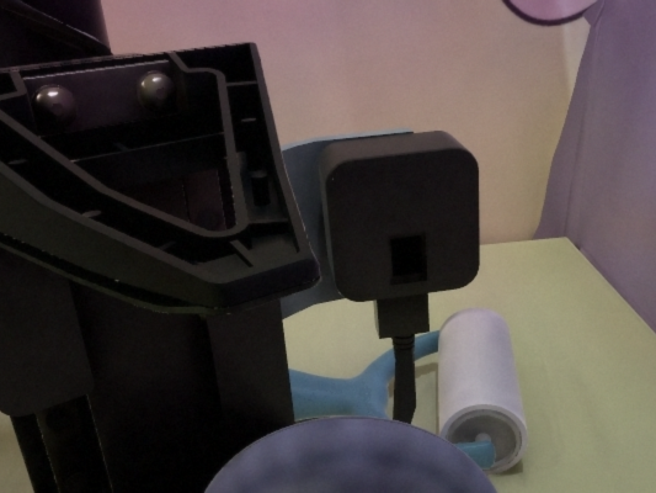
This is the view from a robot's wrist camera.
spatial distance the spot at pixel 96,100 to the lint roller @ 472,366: 0.277 m
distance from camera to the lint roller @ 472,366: 0.357 m
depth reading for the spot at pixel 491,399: 0.328 m
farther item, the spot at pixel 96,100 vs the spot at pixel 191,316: the spot at pixel 191,316
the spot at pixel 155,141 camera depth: 0.135 m
